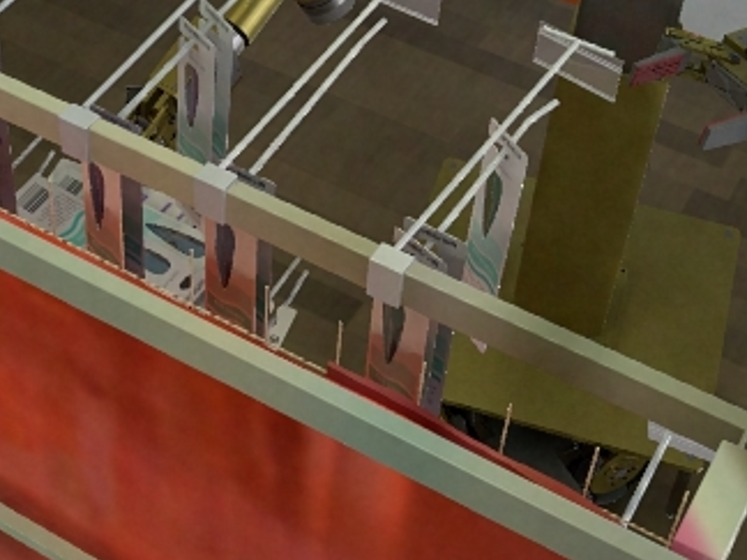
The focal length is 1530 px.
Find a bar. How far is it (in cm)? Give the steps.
Pixel: (662, 395)
Edge pixels: (403, 282), (746, 438)
Apparent span = sqrt((746 - 403)^2 + (438 - 282)^2) = 377 px
Actual span ≈ 24.4 cm
Distance = focal length * actual span / apparent span = 1530 * 24.4 / 377 = 99.0 cm
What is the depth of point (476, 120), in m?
3.09
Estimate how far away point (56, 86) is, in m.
3.13
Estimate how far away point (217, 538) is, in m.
1.21
